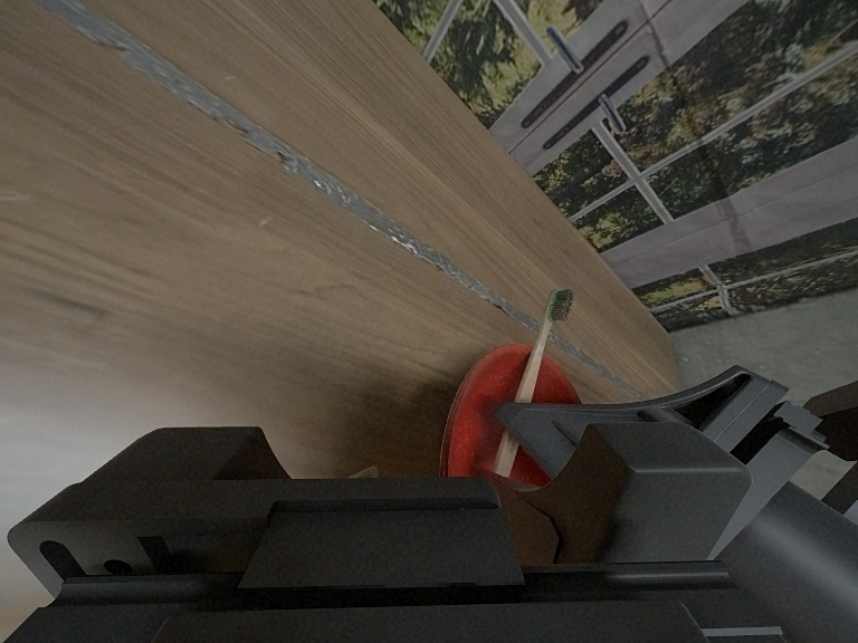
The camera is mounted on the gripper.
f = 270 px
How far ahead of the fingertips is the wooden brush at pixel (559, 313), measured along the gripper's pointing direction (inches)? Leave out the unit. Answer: 3.3
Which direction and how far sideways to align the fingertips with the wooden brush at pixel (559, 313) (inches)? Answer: 4.1 to the right
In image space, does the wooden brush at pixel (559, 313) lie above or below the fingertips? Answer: above
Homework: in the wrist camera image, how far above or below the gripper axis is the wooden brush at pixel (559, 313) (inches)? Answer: 2.5 up
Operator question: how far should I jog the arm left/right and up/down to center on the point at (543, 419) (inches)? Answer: 2.9 to the right, 0.6 up
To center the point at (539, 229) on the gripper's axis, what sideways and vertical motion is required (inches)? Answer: 6.8 to the right, 4.6 up
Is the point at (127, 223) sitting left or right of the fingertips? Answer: left
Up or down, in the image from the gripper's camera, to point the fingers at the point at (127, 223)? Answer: up
